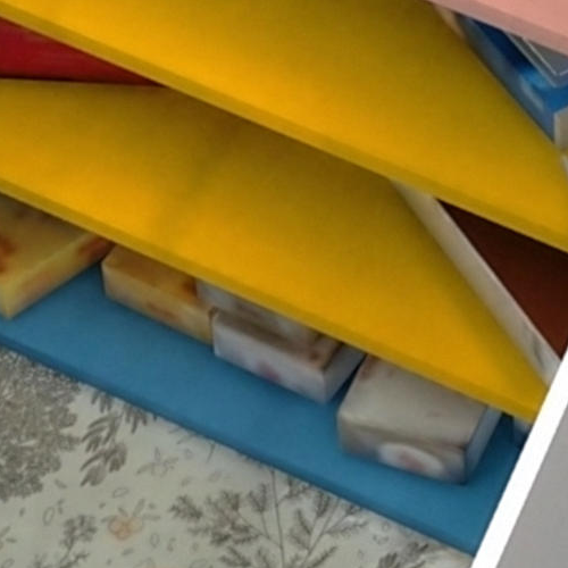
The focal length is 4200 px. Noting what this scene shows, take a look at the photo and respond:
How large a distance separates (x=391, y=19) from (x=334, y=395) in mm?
267

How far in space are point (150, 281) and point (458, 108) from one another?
30.4 cm

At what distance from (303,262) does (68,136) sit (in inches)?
5.84

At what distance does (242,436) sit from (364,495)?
0.074 metres

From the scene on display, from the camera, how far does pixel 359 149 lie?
1924 mm

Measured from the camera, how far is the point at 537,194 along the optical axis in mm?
1900

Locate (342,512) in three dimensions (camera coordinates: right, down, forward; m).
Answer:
(0.030, 0.117, 2.136)

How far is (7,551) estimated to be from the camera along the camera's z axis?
6.994 feet

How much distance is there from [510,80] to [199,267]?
0.214 metres

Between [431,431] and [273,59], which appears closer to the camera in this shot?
[273,59]

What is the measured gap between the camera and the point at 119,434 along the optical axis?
7.142 feet

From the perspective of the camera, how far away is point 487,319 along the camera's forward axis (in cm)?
202.7

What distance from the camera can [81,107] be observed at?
213.2cm

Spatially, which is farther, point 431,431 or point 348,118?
point 431,431

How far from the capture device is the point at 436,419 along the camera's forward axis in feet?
6.942

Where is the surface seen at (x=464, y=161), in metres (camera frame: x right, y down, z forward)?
(0.082, -0.056, 1.915)

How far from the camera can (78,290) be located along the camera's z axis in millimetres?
2225

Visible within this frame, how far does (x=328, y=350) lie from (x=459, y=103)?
0.249m

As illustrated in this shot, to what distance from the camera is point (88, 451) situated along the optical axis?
2.171 meters

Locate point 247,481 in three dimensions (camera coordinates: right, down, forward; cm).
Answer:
(-1.9, 10.1, 215.3)
